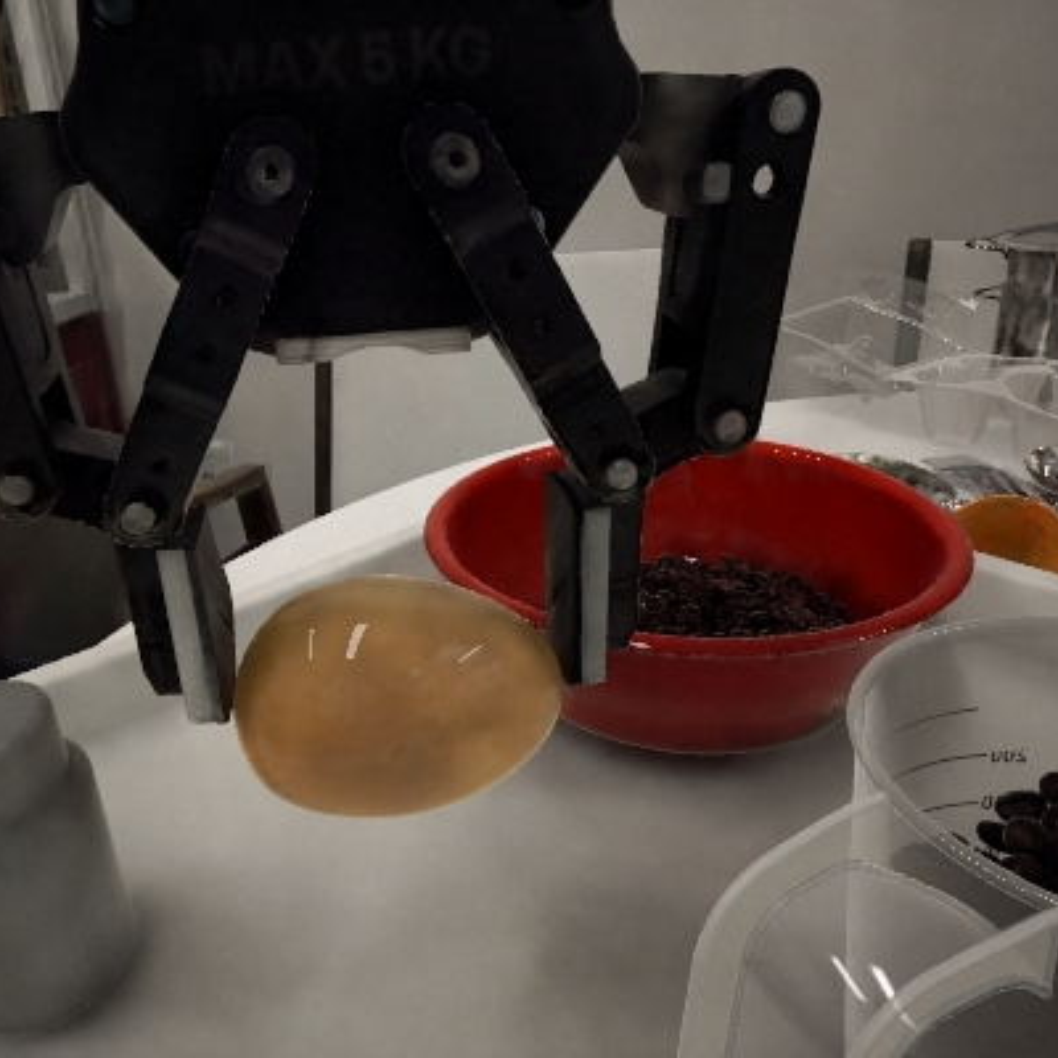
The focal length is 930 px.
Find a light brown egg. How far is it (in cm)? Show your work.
Location: (432, 736)
Edge pixels: (232, 696), (563, 696)
Span in pixels = 563 - 232 = 331 px
True span ≈ 6.1 cm
Distance from the camera = focal length * true span / span in pixels = 930 * 6.1 / 331 = 17.1 cm
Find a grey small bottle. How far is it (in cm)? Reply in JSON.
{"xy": [14, 908], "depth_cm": 19.3}
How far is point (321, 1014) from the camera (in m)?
0.207
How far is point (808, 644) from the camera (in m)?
0.225
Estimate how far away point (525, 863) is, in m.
0.244
